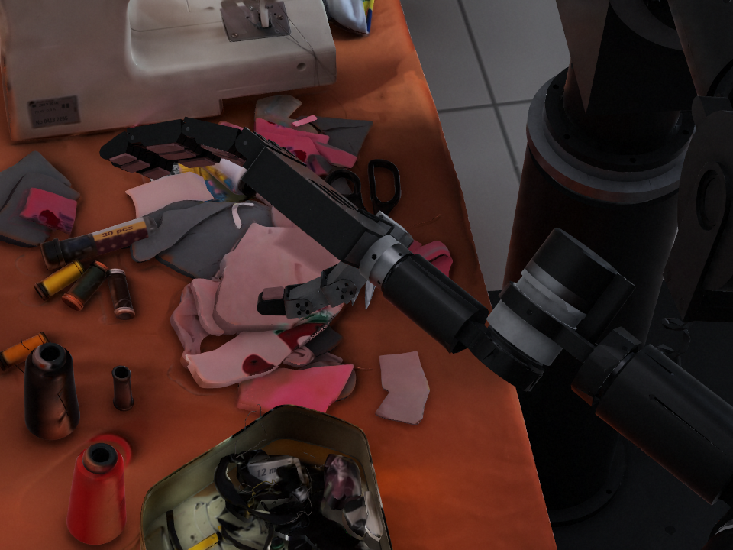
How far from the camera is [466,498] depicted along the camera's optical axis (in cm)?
184.1

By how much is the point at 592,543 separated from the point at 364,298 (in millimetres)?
487

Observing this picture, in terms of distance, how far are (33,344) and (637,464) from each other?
2.680 feet

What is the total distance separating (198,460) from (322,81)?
0.539 metres

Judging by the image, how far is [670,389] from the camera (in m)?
1.580

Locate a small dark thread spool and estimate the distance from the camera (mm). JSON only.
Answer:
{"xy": [123, 399], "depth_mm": 1871}

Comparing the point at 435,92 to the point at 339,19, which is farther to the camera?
the point at 435,92

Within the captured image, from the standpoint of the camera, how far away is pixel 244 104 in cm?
216.2

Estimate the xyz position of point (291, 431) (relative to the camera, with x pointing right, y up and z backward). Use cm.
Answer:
(-7.5, -15.6, -186.3)

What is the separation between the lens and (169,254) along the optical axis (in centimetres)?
200.5

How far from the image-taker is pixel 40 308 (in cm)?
196.2

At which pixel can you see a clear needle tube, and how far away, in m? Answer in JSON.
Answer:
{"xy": [143, 231], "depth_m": 2.005}

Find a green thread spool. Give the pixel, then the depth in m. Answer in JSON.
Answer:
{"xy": [78, 292], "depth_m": 1.958}

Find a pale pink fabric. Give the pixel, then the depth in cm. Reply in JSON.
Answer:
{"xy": [404, 367], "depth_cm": 193.3}

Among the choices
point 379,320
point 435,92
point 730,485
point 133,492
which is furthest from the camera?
point 435,92

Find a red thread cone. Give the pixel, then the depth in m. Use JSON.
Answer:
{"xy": [85, 510], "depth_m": 1.741}

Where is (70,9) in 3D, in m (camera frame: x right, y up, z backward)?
(-0.311, 0.279, -1.972)

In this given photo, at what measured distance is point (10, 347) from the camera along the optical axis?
75.09 inches

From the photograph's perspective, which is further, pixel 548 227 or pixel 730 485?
pixel 548 227

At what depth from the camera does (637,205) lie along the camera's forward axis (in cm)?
185.2

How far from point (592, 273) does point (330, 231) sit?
237mm

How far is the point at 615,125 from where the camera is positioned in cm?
179.6
